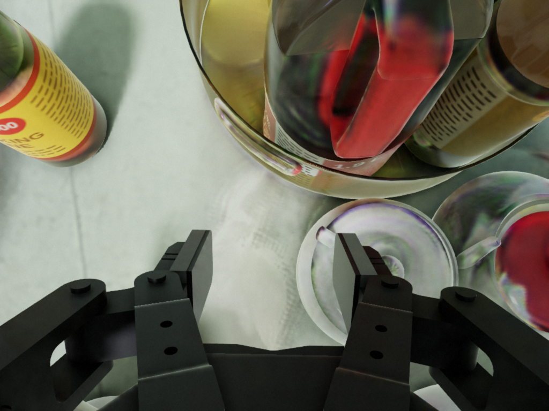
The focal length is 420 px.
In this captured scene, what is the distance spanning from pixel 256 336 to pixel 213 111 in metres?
0.192

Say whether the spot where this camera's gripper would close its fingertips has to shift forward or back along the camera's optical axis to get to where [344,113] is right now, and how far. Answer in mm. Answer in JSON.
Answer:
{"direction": "forward", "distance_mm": 75}

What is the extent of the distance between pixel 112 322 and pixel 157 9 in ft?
1.136

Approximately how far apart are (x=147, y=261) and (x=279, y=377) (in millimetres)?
279

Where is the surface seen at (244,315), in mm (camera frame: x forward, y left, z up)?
(333, 24, -88)

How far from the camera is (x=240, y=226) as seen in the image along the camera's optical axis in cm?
34.6

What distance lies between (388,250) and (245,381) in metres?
0.199

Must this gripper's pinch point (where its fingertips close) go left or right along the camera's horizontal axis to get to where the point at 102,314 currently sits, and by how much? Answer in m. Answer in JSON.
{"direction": "left", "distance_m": 0.043}

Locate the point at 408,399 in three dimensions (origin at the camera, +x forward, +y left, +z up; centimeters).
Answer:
(6.4, -2.0, -3.0)

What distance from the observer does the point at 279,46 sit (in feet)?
0.619

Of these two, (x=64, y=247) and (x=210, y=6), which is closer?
(x=64, y=247)

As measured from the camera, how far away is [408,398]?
6.4 cm

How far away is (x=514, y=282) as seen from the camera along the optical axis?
0.257 metres

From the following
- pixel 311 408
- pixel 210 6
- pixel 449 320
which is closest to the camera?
pixel 311 408

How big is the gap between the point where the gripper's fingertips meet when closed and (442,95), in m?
0.181

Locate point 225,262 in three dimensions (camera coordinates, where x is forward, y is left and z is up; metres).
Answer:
(0.340, 0.039, -0.046)

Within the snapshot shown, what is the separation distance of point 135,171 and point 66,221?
69mm

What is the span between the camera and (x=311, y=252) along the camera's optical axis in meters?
0.274

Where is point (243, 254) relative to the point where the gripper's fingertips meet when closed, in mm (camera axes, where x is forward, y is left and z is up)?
(185, 25, -20)

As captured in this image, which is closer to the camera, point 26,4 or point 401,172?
point 401,172

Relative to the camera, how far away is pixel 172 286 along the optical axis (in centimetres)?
11.1

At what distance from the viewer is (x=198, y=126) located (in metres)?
0.359

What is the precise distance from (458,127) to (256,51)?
0.591 feet

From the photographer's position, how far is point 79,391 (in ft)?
0.334

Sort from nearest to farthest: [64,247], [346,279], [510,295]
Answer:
1. [346,279]
2. [510,295]
3. [64,247]

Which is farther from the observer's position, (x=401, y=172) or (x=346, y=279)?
(x=401, y=172)

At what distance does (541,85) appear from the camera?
21.1 centimetres
